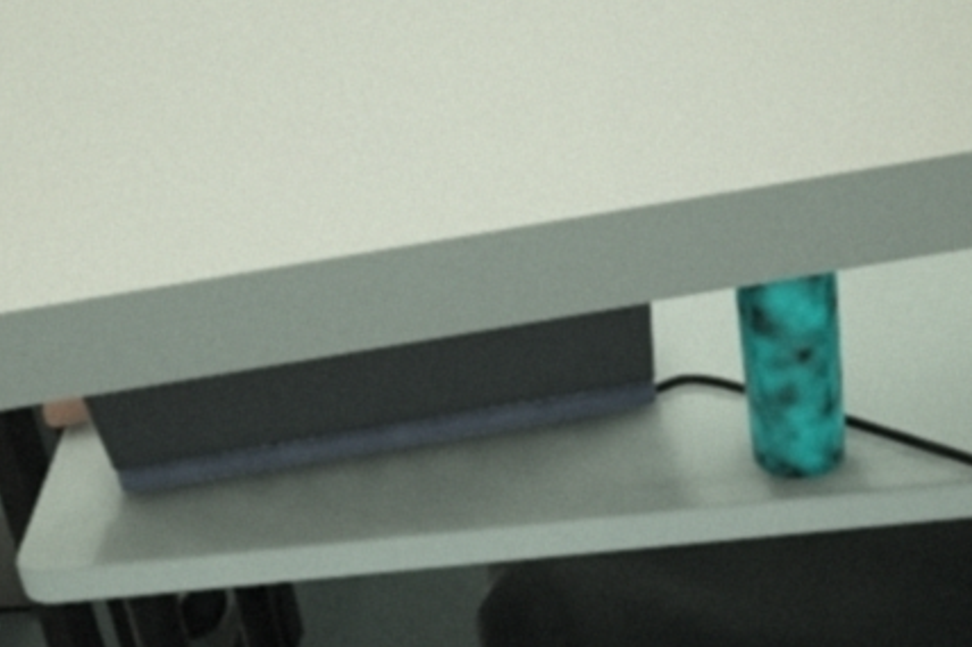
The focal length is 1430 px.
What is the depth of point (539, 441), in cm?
72.9
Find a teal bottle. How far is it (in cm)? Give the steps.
Location: (789, 380)
Endpoints: (745, 379), (842, 373)
Size in pixels = √((842 - 745)² + (379 - 373)²) = 97 px
Physical size ≈ 4.4 cm
Distance from the camera = focal length · physical size / size in pixels = 1430 · 4.4 / 97 = 64.9 cm
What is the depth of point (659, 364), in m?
0.781
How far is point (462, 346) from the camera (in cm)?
70.3
